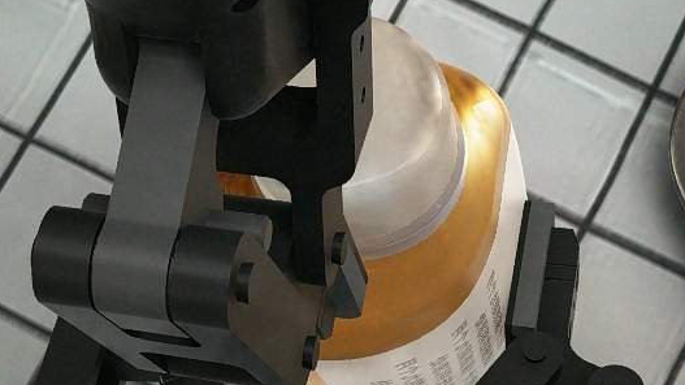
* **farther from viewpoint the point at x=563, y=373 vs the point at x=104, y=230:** point at x=563, y=373
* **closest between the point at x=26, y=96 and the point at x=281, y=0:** point at x=281, y=0
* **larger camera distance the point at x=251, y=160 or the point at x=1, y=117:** point at x=1, y=117
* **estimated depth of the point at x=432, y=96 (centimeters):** 32.8
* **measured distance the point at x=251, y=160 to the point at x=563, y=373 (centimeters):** 16.5
